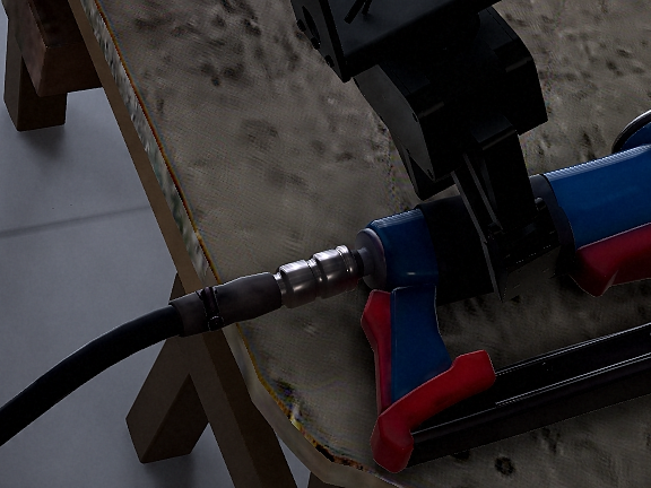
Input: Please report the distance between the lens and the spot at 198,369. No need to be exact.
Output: 6 feet
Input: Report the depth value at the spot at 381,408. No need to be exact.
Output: 3 feet
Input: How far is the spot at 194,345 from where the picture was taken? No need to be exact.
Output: 6 feet
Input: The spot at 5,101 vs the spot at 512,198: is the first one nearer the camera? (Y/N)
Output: N
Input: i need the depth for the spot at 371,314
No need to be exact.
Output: 4 feet
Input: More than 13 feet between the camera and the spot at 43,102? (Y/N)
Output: N
